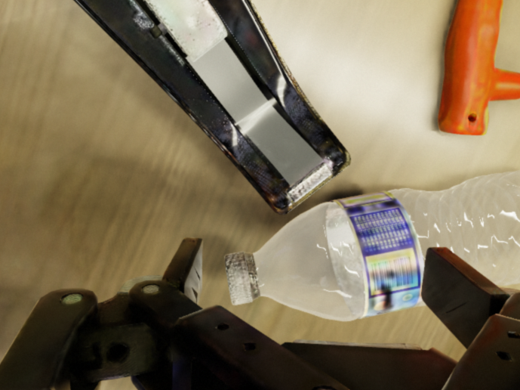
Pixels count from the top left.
Query: does the large orange hex key near (471, 111) fall within 9 centimeters of gripper tips
Result: No
Query: Can you confirm the jaws are lined up with the black tape dispenser to within 5 centimeters?
Result: No
Query: How far should you strafe to line up with point (370, 259)? Reply in plain English.
Result: That's 3.5 centimeters right.
Query: Wrist camera view: which way, up or down, to aim the gripper at point (370, 259)? Reply in plain English.
Result: The gripper should go down.
Query: What depth would a depth sensor at the camera report for the black tape dispenser? Reply in plain English.
Result: Its depth is about 18.9 centimeters.
